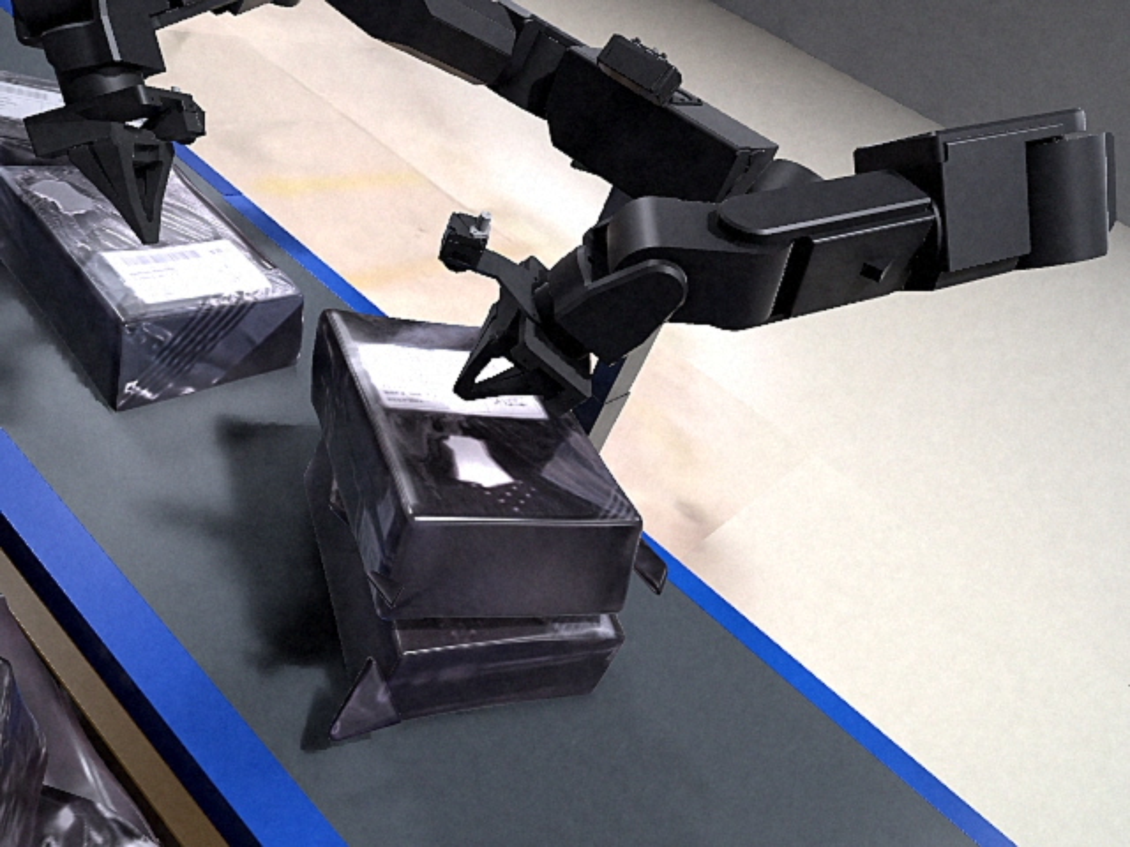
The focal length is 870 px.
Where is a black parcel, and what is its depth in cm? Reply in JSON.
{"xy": [532, 494], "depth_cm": 70.4}
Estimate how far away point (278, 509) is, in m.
0.915
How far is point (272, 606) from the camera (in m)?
0.818
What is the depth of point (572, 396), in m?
0.578
